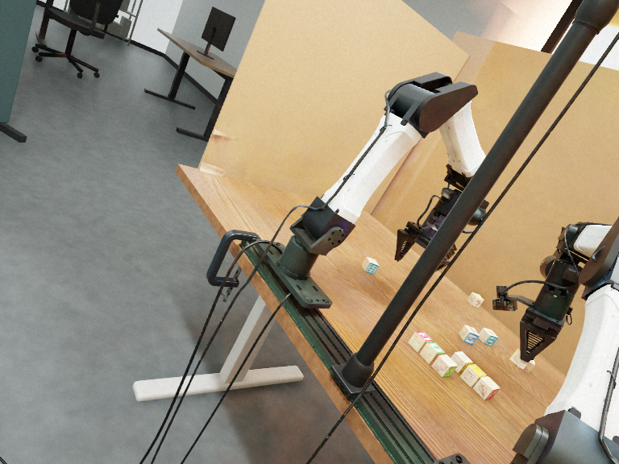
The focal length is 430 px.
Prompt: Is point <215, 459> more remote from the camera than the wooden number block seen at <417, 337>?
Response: Yes

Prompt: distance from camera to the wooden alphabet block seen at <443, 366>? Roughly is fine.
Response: Estimated at 81 centimeters.

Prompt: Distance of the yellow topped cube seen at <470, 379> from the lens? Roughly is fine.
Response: I'd estimate 83 centimeters.

